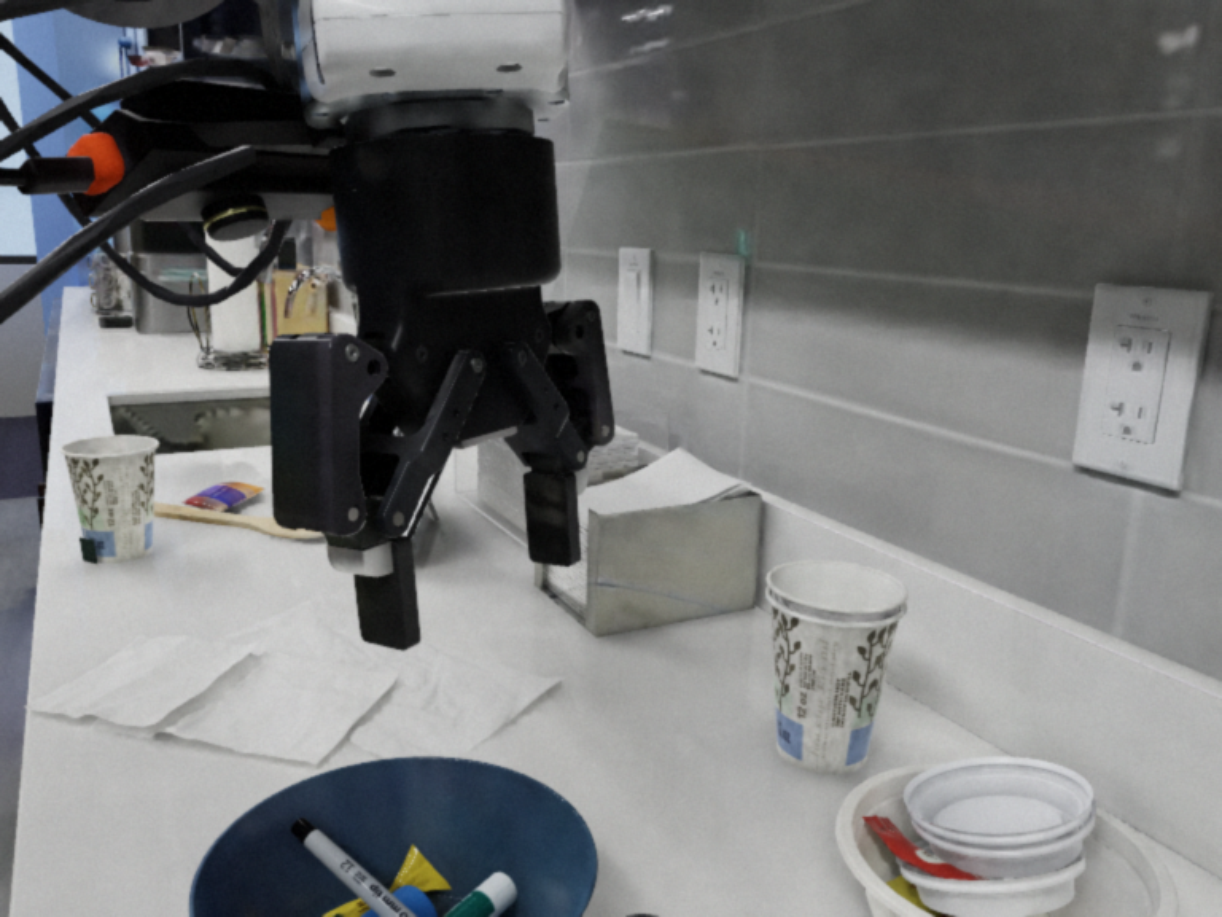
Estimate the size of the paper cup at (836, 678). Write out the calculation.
Real span ~ 14.2 cm
Endpoints: (836, 560), (836, 775)
Span in the image = 775 - 560 = 215 px
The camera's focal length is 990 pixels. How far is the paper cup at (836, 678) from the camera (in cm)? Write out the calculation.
Distance from the camera = focal length * real span / span in the image = 990 * 14.2 / 215 = 65.4 cm
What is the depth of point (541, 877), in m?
0.489
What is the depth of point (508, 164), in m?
0.308
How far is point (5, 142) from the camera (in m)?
0.284
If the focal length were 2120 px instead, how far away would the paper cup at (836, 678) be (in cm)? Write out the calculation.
Distance from the camera = focal length * real span / span in the image = 2120 * 14.2 / 215 = 140.0 cm
